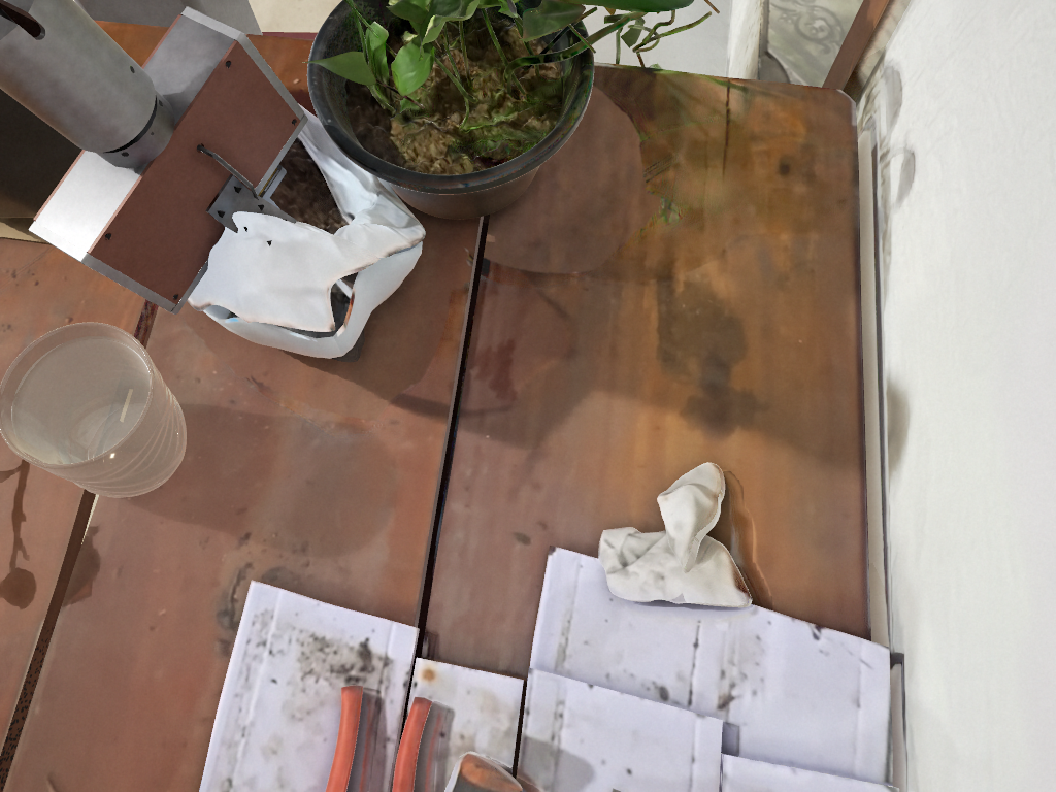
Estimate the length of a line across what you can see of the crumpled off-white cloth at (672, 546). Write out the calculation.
Real size ≈ 7.6 cm
Edges: (601, 563), (712, 538)
Apparent size = √((712 - 601)² + (563 - 538)²) = 114 px
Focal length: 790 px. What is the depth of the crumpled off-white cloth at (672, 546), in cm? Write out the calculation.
Depth = focal length × real size / apparent size = 790 × 7.6 / 114 = 52.7 cm
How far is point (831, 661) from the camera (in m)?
0.506
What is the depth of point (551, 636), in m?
0.512
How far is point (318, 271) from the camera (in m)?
0.496
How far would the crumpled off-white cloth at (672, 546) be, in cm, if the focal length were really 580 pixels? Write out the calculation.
Depth = focal length × real size / apparent size = 580 × 7.6 / 114 = 38.7 cm
